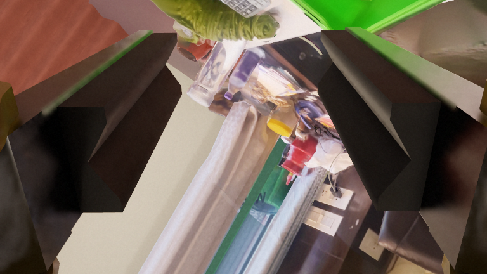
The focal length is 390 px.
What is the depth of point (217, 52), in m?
1.21
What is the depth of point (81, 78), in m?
0.07
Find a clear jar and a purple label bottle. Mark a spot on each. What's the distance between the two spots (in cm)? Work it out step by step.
Clear jar: at (220, 64), depth ~ 119.8 cm
Purple label bottle: at (243, 68), depth ~ 129.7 cm
Gap in the image plane ~ 6.8 cm
Depth gap = 129.7 - 119.8 = 9.9 cm
Distance = sqrt(gap in the image plane**2 + depth gap**2) = sqrt(6.8**2 + 9.9**2) = 12.0 cm
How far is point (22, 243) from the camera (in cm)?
5.5
